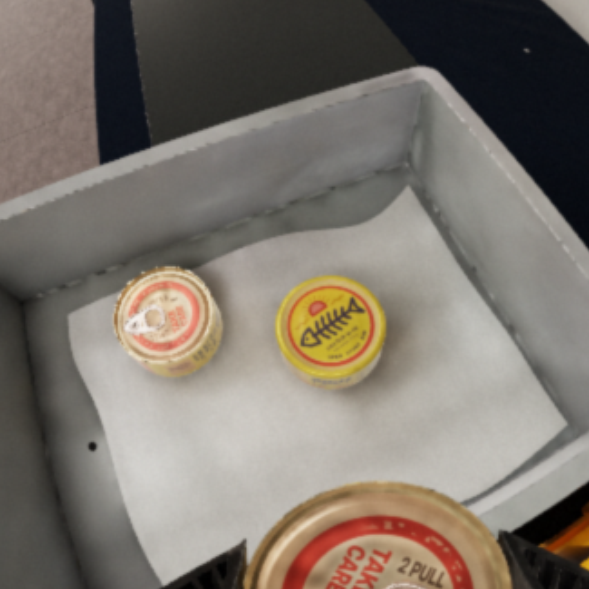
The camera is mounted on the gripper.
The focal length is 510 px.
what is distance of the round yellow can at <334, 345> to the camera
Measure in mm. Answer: I'd estimate 332 millimetres.
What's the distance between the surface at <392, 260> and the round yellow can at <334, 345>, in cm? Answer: Around 9.9 centimetres, point to point.
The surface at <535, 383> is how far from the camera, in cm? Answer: I'd say 34.0 centimetres.
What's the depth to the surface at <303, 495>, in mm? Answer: It's 323 millimetres away.
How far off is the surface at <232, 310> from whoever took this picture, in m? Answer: That's 0.383 metres.
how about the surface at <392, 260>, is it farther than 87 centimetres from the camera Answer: Nope.
